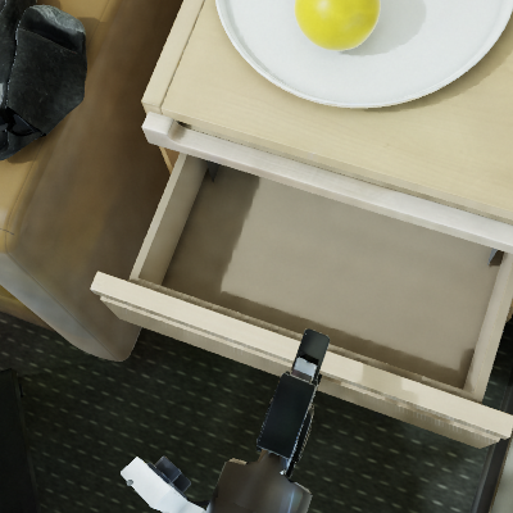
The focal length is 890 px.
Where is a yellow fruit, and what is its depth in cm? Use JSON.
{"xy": [336, 21], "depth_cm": 73.1}
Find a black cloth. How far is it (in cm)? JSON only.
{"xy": [25, 64], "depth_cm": 81.3}
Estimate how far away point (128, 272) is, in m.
1.25
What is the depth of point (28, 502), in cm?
136.3
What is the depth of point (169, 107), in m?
0.80
